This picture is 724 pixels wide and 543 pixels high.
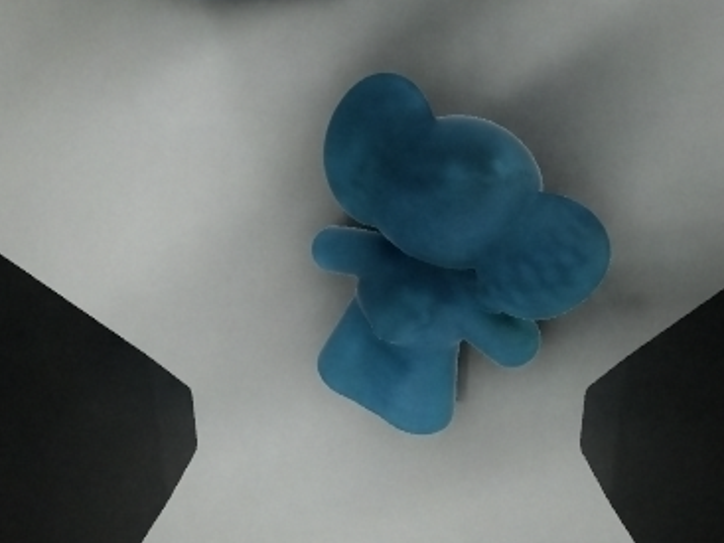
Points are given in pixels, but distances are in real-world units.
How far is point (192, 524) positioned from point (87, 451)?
20.5 cm

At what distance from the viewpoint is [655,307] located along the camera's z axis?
0.151 meters

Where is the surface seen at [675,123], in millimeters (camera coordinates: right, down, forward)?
(80, -38, 141)

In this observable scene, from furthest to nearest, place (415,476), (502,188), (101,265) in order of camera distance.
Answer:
(101,265)
(415,476)
(502,188)

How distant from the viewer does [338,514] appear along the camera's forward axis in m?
0.213

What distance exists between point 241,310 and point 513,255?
11.4cm

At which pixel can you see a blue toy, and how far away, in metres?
[429,235], 0.138 metres

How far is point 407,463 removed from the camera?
7.69 inches

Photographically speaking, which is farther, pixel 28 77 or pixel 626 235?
pixel 28 77

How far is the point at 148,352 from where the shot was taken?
0.238m

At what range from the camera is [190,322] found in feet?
0.739

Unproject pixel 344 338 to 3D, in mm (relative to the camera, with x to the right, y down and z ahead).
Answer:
(-5, 19, 166)

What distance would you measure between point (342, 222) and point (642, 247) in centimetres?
9.1

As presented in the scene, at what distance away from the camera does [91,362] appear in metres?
0.067

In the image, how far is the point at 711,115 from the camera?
137 millimetres

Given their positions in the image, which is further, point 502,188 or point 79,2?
point 79,2

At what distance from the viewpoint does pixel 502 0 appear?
0.153m

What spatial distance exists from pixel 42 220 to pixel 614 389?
0.802ft
